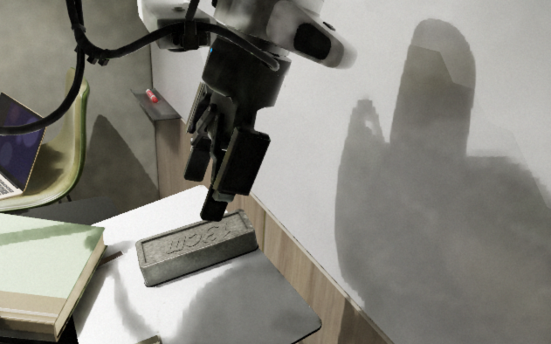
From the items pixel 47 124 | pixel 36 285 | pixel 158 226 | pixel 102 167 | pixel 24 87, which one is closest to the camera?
pixel 47 124

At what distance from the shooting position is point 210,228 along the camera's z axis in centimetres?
49.3

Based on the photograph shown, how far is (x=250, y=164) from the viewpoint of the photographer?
378mm

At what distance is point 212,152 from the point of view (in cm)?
40.2

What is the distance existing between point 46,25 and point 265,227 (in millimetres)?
1035

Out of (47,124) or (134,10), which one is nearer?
(47,124)

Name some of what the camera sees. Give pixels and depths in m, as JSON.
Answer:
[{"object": "dark grey block", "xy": [229, 243], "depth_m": 0.473}]

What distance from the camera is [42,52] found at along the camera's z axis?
55.96 inches

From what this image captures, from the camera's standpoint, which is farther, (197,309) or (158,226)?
(158,226)

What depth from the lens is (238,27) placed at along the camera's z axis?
36.1 cm

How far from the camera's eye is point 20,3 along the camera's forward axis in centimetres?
134.2

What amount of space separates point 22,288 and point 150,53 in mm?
1299

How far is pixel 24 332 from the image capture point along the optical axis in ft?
1.289

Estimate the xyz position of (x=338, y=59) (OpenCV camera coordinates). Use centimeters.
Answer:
(5.0, -8.9, 35.1)

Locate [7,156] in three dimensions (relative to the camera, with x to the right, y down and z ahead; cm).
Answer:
(-76.1, -4.3, 125.3)

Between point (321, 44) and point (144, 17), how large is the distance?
0.148 m

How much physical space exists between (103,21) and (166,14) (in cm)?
131.5

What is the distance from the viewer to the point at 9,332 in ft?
1.292
